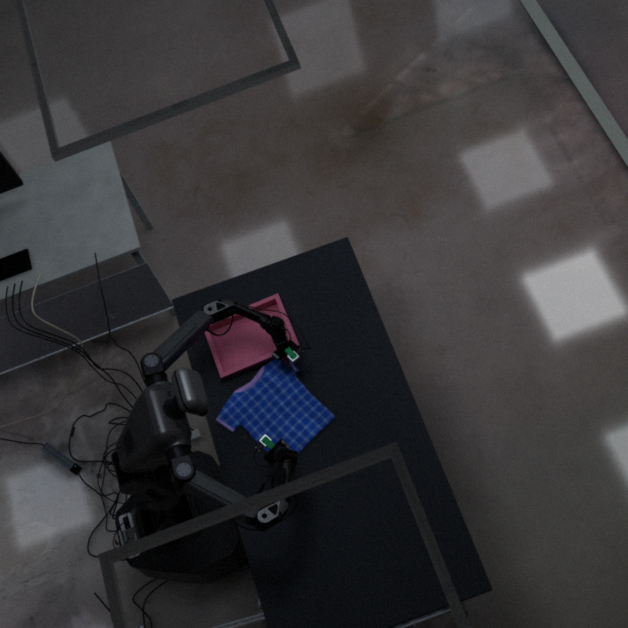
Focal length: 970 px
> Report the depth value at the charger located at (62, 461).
17.3 feet
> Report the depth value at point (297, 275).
15.0 feet
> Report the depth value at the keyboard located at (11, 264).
16.5 feet
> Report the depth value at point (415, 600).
12.4 feet
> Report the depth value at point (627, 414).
16.2 feet
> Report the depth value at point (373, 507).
13.1 feet
